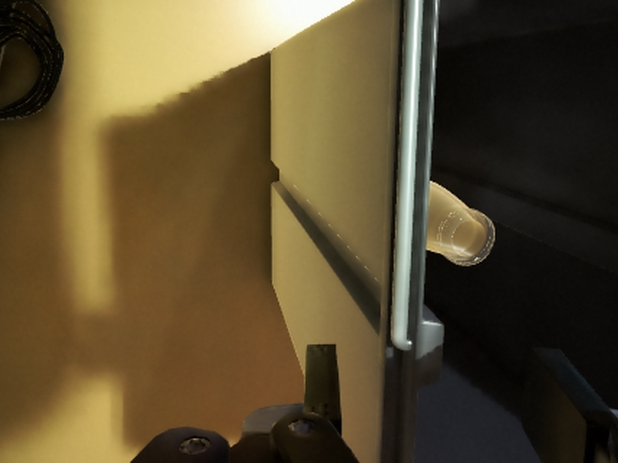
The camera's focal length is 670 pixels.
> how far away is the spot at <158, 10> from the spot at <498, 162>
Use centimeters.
26.4 centimeters
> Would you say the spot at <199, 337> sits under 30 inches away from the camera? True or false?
true
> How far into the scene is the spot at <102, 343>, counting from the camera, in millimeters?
531 millimeters
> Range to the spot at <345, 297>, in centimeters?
27.1 centimeters
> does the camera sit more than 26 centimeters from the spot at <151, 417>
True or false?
true
